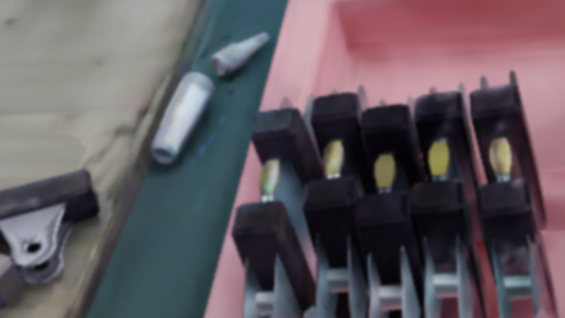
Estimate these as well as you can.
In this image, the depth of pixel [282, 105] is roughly 46 cm.
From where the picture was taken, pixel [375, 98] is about 55 cm away.
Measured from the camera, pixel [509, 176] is 40 cm away.
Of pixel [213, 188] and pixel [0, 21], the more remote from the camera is pixel [0, 21].
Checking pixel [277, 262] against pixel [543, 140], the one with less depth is pixel [277, 262].
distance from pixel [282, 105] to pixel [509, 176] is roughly 10 cm
